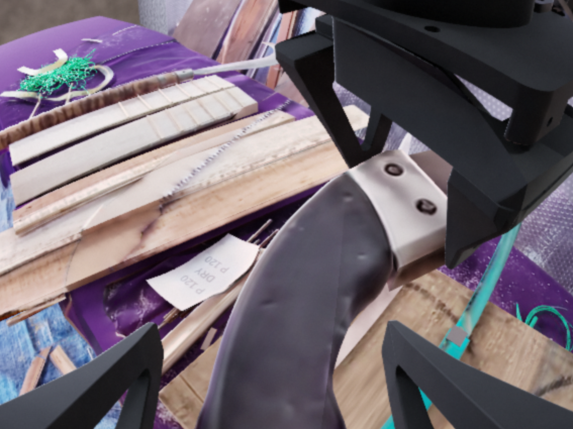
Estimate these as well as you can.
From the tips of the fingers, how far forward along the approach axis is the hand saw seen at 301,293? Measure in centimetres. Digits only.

1.4

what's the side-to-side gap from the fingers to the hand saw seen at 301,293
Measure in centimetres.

right 1.0

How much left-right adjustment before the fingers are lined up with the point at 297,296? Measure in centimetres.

right 0.8

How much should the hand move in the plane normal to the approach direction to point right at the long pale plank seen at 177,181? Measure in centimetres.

left 11.4, down 5.8

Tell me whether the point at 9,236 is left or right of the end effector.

left

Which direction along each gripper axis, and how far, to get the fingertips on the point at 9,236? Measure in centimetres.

left 30.4, down 8.4, forward 22.0

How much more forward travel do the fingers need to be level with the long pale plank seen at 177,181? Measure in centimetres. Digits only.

32.1

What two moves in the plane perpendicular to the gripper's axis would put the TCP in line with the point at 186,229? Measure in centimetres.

left 9.3, down 9.4

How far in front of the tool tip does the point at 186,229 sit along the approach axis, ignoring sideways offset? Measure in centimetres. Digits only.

26.3

